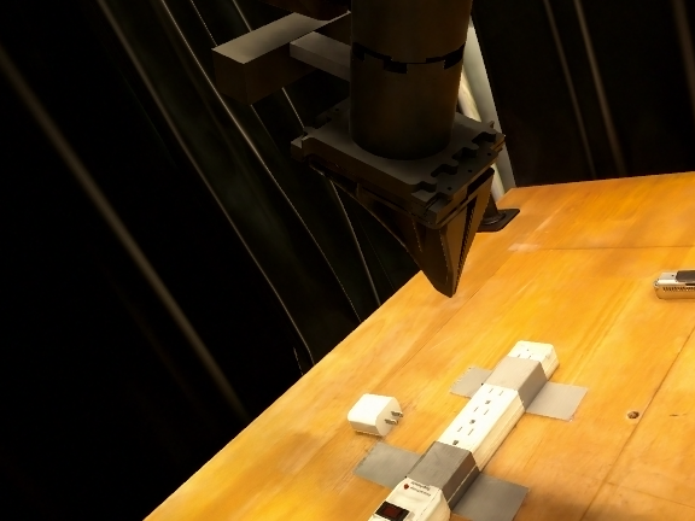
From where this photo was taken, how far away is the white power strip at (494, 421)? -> 57.6 centimeters
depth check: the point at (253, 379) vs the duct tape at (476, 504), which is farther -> The point at (253, 379)
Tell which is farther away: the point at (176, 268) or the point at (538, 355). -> The point at (176, 268)
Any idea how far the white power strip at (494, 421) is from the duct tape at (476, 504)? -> 8.0 centimeters
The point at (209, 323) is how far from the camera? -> 83.7 centimeters
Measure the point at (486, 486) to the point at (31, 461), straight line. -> 51.3 centimeters
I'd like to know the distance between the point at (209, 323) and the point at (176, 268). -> 8.8 centimeters
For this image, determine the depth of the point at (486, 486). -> 54.4 centimeters
